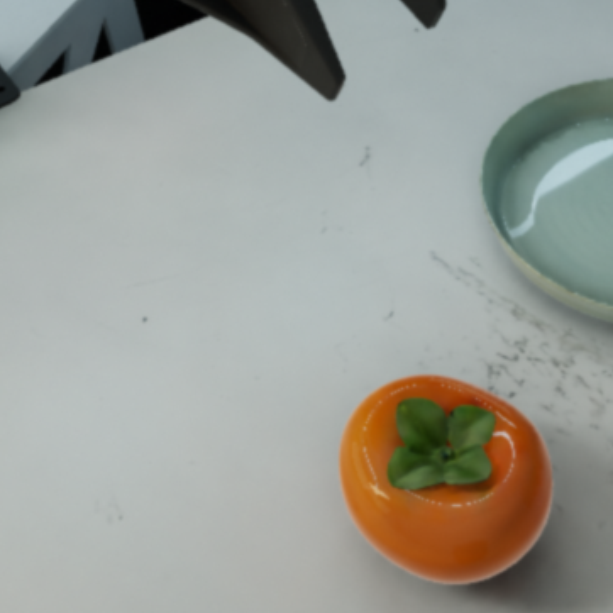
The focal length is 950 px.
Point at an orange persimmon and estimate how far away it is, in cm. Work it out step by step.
Position in the image: (442, 463)
Edge pixels: (344, 429), (543, 529)
Span in the image = sqrt((543 - 344)**2 + (529 - 429)**2) = 223 px
Real span ~ 8.6 cm
Distance from the camera = focal length * real span / span in the image = 950 * 8.6 / 223 = 36.6 cm
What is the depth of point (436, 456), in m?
0.372
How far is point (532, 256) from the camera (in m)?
0.503
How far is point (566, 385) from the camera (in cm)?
45.3
